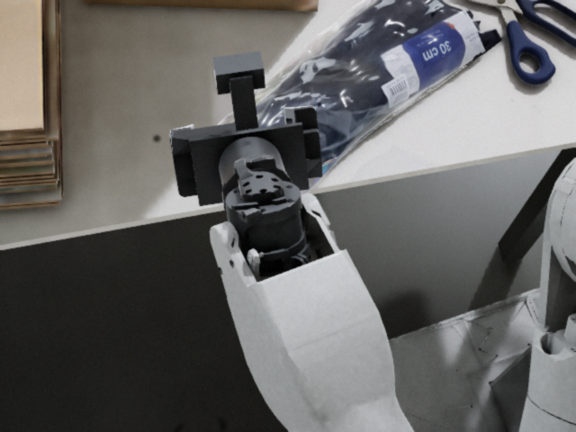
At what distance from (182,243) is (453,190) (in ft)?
1.82

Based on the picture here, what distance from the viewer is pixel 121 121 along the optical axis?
1512 millimetres

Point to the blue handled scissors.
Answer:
[523, 41]

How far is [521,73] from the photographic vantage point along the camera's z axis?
1532mm

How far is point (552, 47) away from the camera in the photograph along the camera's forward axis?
156.0cm

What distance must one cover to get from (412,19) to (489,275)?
3.267 ft

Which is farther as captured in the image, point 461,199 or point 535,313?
point 461,199

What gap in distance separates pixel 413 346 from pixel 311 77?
0.76m

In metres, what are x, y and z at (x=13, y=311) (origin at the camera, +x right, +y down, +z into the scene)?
(-0.531, 0.185, 2.372)

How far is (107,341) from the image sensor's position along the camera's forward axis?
2.36 metres

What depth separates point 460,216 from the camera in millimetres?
2459

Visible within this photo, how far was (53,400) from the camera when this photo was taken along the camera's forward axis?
232.2cm

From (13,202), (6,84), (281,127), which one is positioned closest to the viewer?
(281,127)

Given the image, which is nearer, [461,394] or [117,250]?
[461,394]

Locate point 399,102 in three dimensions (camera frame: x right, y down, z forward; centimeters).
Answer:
(13.6, -13.9, 150.0)

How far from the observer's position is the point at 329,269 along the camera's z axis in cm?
97.4

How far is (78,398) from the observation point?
2.33 metres

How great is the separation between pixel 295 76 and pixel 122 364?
101.4 cm
